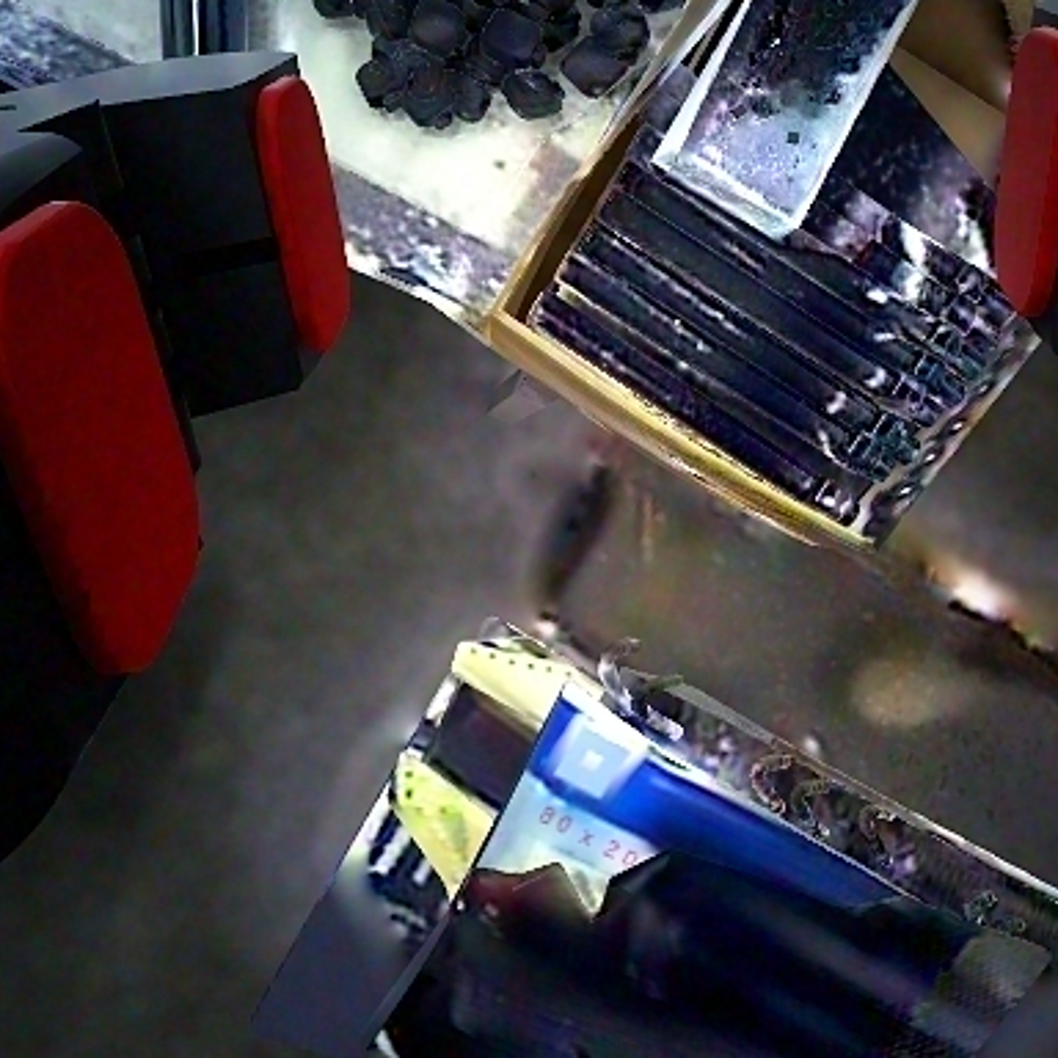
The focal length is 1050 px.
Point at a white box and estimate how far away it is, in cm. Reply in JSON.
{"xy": [775, 59], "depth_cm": 51.5}
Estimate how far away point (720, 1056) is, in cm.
60.4
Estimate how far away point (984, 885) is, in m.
0.689
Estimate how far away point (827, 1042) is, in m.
0.621
